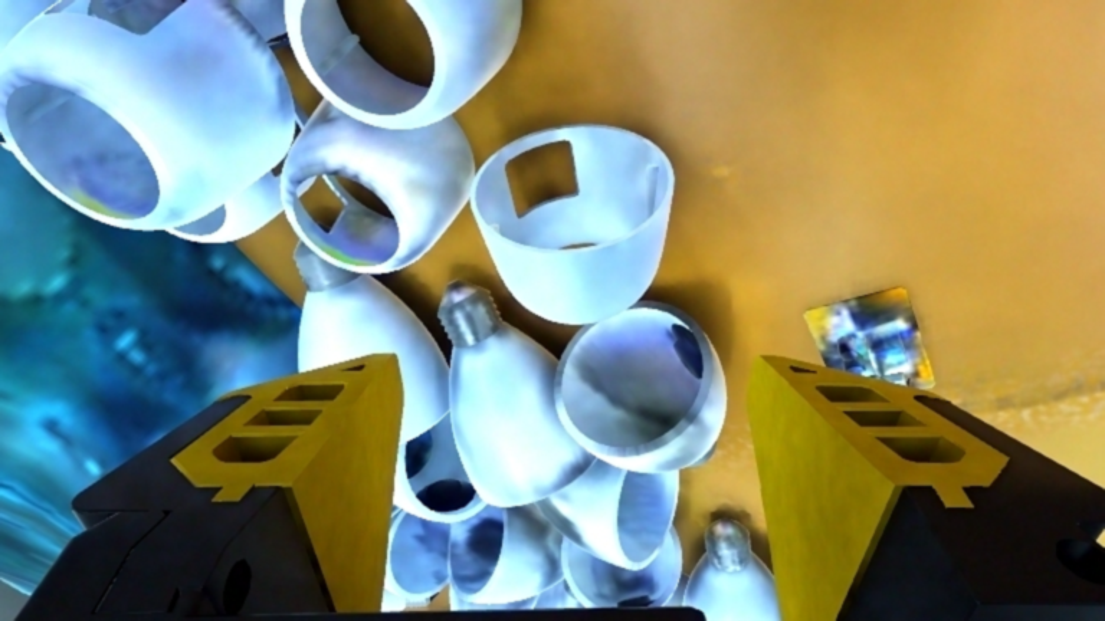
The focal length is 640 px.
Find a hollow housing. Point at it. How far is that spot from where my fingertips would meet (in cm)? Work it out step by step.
Where the fingertips would meet: pixel (575, 380), depth ≈ 14.6 cm
Hollow housing: pixel (592, 289), depth ≈ 20.4 cm
Forward = object depth − fingertip depth = 20.4 − 14.6 = 5.8 cm
Right of the fingertips ≈ 0.7 cm
Down from the fingertips ≈ -2.3 cm
Straight-line distance = √(forward² + right² + down²) = √(5.8² + 0.7² + (-2.3)²) = 6.3 cm
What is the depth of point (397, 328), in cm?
28.5
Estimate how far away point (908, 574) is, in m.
0.081
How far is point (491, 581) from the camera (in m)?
0.360
